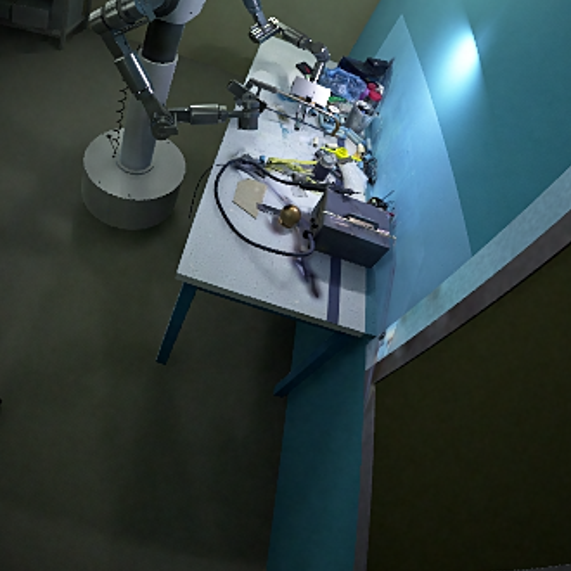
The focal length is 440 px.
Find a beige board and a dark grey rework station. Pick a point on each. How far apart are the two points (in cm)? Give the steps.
Beige board: pixel (250, 191), depth ≈ 147.2 cm
Dark grey rework station: pixel (371, 251), depth ≈ 141.0 cm
Offset in the image plane ≈ 45.1 cm
Depth offset = 147.2 − 141.0 = 6.2 cm
Distance = √(offset in the image plane² + depth offset²) = √(45.1² + 6.2²) = 45.5 cm
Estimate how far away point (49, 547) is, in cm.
121.8
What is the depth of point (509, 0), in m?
1.070
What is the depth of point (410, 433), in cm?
99.4
